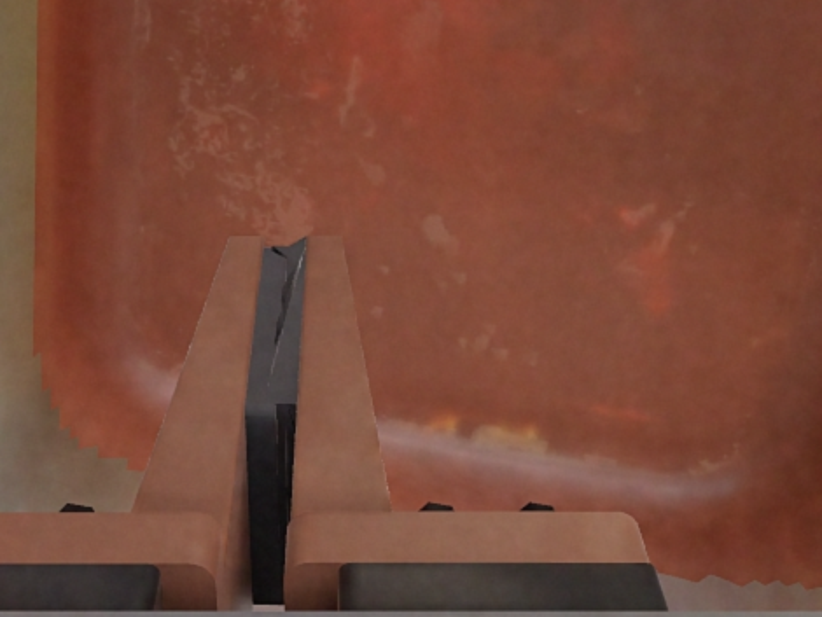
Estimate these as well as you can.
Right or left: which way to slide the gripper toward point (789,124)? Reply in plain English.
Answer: Relative to my fingers, point (789,124) is on my right.
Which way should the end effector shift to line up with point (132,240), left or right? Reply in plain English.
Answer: Horizontally, point (132,240) is offset from the gripper to the left.
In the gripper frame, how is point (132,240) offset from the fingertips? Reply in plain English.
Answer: Measured from the fingertips in the gripper's frame, point (132,240) lies 5.6 cm to the left, 8.8 cm down and 20.6 cm forward.
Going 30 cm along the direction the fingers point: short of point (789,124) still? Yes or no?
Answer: no
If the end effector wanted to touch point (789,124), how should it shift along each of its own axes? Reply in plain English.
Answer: In the end effector's own frame, reaching point (789,124) takes a move of 12.5 cm to the right, 4.1 cm down and 17.9 cm forward.
